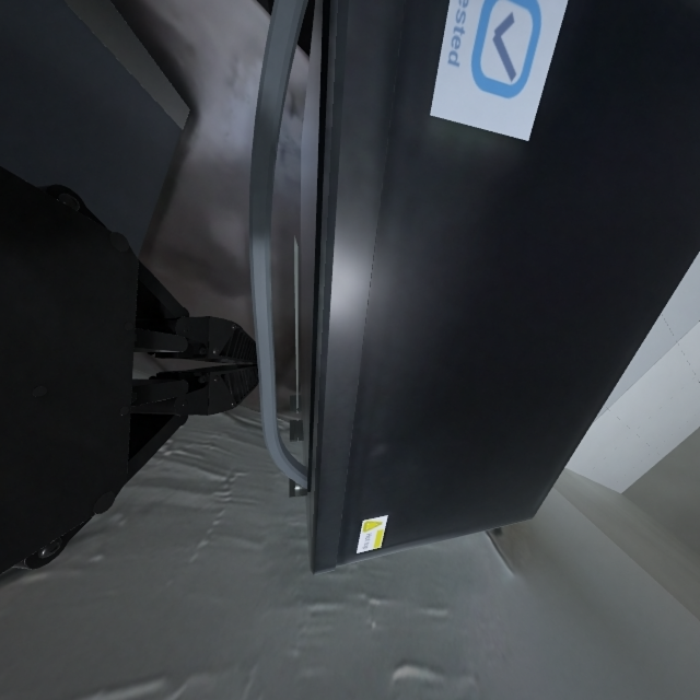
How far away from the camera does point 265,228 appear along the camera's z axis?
119 mm

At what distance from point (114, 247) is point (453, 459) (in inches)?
9.06

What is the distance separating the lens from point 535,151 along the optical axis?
10.9 cm

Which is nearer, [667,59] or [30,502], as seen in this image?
[30,502]

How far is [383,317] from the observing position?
0.125m

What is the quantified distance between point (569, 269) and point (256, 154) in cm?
18.6

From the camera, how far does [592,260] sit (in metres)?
0.142

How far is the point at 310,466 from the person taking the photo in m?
0.189

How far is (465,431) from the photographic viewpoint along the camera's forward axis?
179 mm

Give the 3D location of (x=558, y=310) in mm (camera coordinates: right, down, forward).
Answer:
(137, -26, 151)

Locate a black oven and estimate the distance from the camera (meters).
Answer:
(438, 228), 0.112 meters

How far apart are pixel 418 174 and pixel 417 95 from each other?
25mm

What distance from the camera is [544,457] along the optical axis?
0.222 metres

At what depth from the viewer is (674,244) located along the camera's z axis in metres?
0.152

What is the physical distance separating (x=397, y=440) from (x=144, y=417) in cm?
14.4

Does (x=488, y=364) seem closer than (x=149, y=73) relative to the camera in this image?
Yes

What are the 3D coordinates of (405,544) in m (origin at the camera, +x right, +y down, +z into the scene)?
(0.055, 0.192, 0.227)

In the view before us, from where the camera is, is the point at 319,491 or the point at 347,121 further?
the point at 319,491
